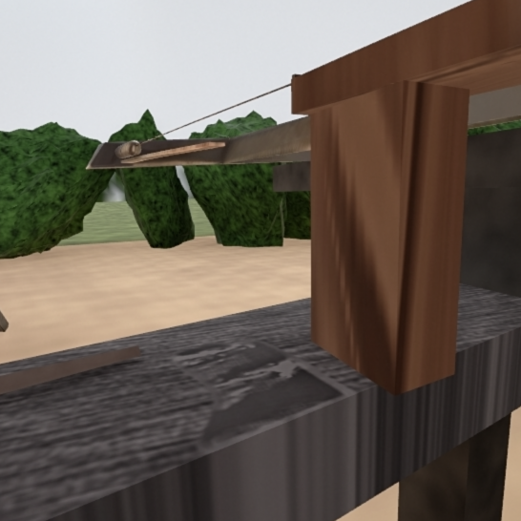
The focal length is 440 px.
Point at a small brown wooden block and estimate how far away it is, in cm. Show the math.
Pixel: (404, 319)
Edge pixels: (429, 18), (429, 383)
Span in the image = 383 - 18 = 365 px
True span ≈ 15.2 cm
Depth = focal length · true span / span in the image = 440 · 15.2 / 365 = 18.3 cm
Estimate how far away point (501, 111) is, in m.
0.266
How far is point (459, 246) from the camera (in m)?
0.203
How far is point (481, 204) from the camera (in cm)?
38.1
